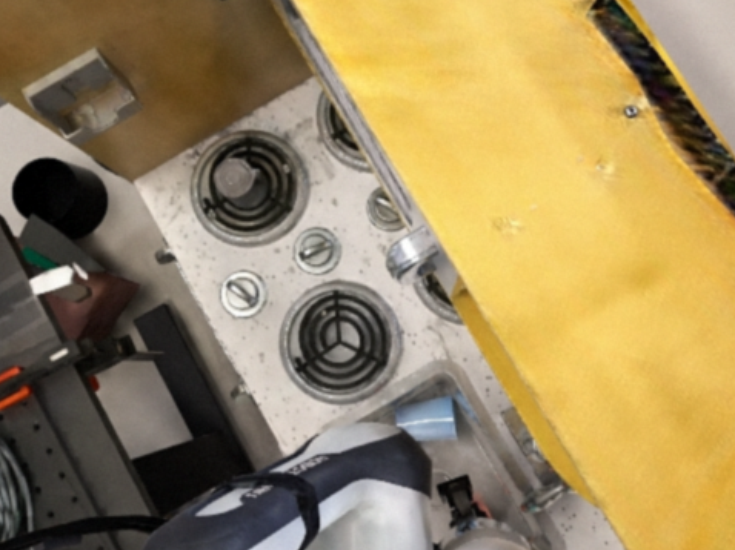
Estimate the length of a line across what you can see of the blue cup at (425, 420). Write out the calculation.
True size: about 4.2 cm
Edge pixels: (423, 402), (428, 440)
Apparent size = sqrt((428 - 423)^2 + (440 - 402)^2) = 38 px
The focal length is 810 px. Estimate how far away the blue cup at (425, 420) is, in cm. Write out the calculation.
Distance = focal length * true size / apparent size = 810 * 4.2 / 38 = 89.5 cm
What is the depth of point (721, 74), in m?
1.472
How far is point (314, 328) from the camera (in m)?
0.874
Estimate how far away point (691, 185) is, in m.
0.468
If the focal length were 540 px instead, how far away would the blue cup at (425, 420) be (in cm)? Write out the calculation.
Distance = focal length * true size / apparent size = 540 * 4.2 / 38 = 59.7 cm
